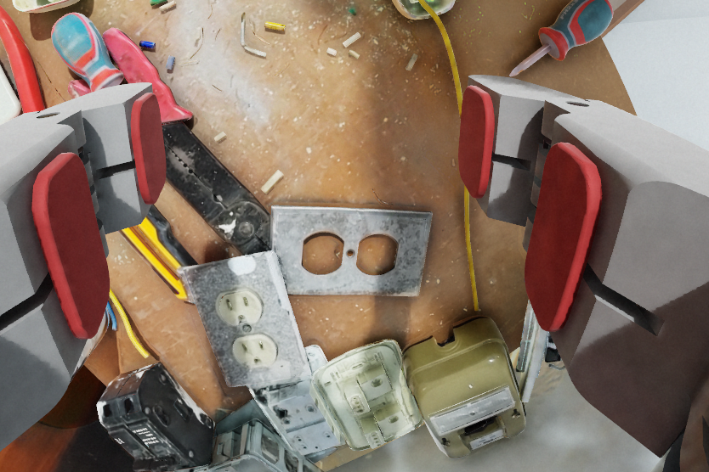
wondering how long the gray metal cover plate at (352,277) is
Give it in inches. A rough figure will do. 4 inches.
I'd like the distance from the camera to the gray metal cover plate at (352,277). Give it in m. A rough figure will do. 0.31 meters.
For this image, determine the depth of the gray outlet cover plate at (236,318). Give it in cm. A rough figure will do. 30 centimeters.
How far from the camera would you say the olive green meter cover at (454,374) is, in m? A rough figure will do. 0.27 meters.
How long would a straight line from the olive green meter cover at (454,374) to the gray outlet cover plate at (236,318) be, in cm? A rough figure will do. 17 centimeters.
